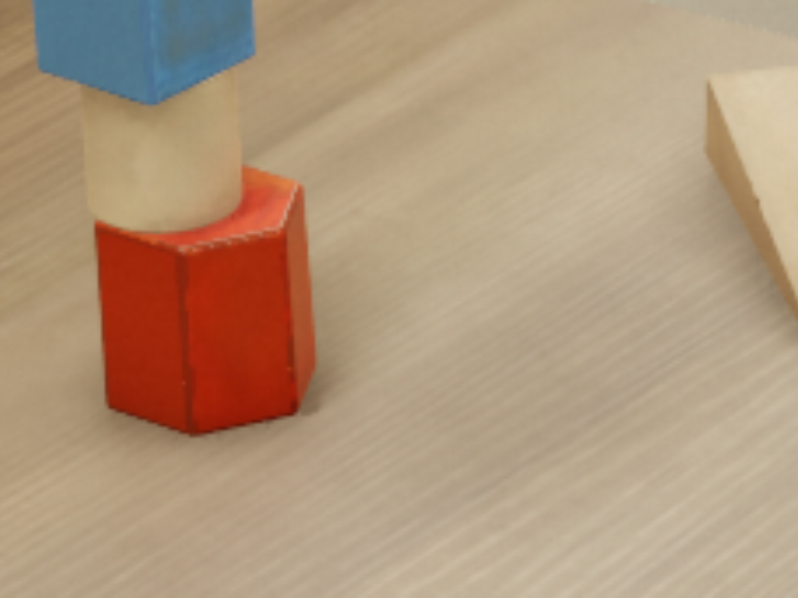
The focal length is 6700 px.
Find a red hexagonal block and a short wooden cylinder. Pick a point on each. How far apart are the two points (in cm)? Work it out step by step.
Red hexagonal block: pixel (211, 365), depth ≈ 127.7 cm
Short wooden cylinder: pixel (127, 190), depth ≈ 126.9 cm
Gap in the image plane ≈ 3.7 cm
Depth gap = 127.7 − 126.9 = 0.8 cm
Total distance = √(gap in the image plane² + depth gap²) = √(3.7² + 0.8²) = 3.8 cm
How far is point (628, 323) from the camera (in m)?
1.32
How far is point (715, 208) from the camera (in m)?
1.36
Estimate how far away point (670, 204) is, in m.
1.37
